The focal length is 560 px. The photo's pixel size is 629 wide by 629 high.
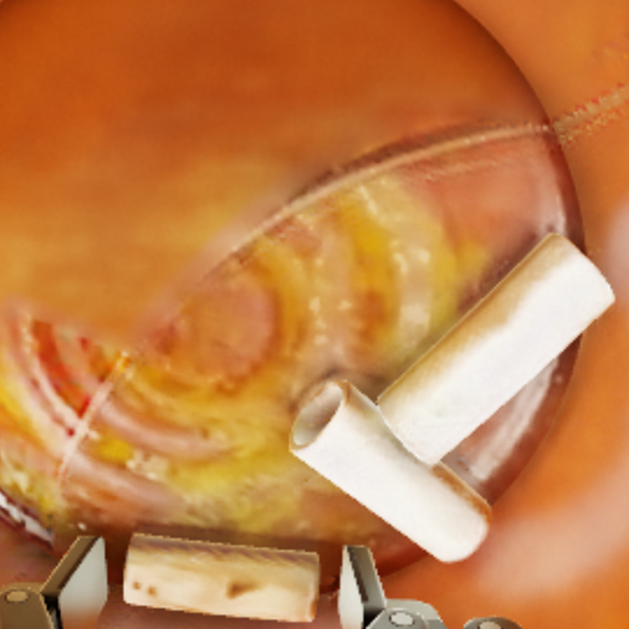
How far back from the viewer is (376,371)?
14.3cm

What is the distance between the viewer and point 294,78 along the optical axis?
0.12 metres

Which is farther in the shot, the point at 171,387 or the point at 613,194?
the point at 171,387

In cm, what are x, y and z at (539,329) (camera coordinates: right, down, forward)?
(5.0, 0.2, 11.8)

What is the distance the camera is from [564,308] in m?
0.12

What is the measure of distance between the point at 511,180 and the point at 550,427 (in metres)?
0.07

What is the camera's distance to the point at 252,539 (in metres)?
0.16

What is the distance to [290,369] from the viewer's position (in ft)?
0.46

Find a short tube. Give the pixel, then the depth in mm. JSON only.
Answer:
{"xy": [210, 574], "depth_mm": 143}

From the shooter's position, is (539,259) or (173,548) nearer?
(539,259)

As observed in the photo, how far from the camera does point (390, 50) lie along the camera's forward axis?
0.381 ft

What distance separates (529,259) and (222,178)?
0.07m

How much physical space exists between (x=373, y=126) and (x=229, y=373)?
0.07 metres

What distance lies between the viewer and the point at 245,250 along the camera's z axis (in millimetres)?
130

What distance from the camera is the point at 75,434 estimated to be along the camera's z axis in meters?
0.14

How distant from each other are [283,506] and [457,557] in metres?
0.05

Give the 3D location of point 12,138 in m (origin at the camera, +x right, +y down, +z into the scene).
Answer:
(-0.070, -0.045, 0.115)
